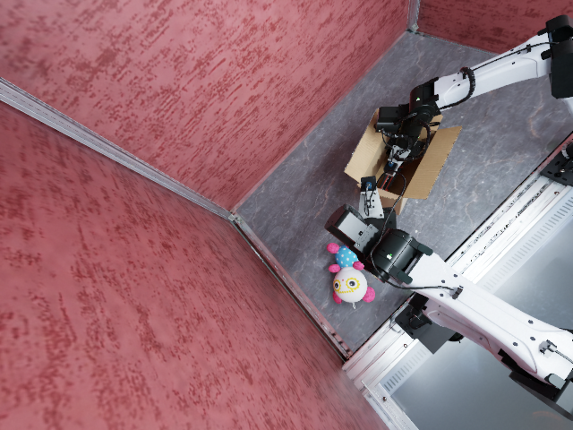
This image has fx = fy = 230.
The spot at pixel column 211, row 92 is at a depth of 0.673 m.
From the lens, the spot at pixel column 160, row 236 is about 0.488 m away.
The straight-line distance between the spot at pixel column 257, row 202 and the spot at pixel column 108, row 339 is 0.789 m.
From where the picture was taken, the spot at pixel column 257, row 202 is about 1.009 m away.
